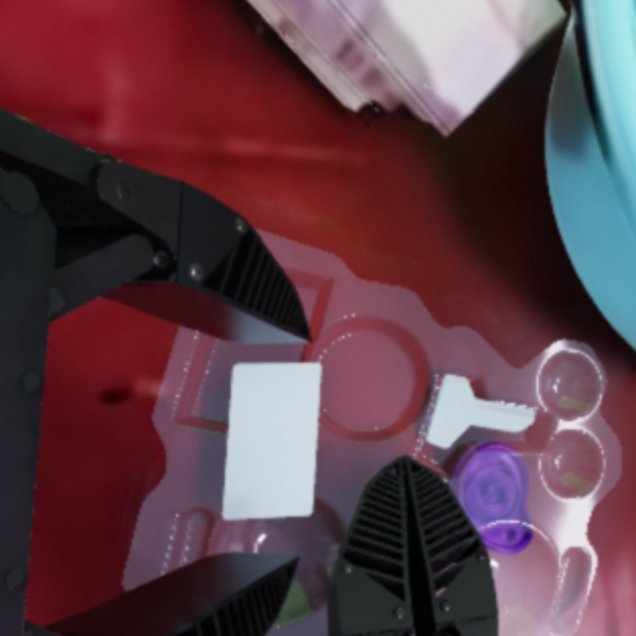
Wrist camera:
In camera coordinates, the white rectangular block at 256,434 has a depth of eight inches.
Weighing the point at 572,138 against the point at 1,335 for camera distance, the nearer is the point at 1,335.
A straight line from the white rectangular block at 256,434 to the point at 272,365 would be one inch long.
